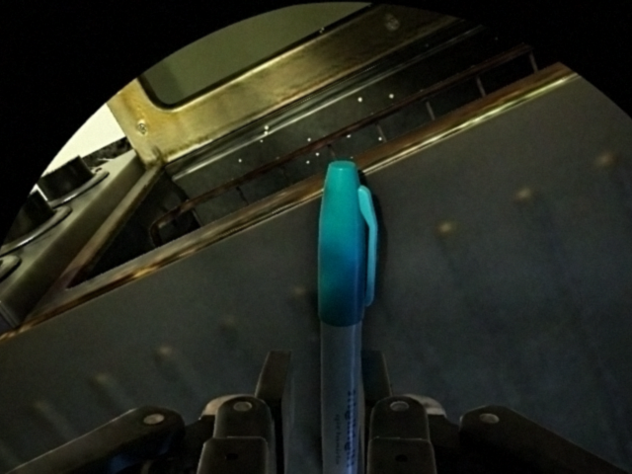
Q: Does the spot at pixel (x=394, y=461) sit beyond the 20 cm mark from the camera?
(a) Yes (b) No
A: b
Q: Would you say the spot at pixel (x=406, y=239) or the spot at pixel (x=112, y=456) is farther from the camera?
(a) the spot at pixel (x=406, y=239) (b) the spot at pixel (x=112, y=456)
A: a
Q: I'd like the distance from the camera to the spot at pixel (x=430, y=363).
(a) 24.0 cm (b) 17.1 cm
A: a
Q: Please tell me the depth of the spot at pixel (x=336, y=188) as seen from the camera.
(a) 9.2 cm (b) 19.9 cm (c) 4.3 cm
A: b
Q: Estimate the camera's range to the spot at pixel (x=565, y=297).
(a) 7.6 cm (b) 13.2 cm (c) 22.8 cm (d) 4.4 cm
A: c
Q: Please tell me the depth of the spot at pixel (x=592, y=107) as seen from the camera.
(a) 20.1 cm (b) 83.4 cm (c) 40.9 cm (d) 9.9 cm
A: a
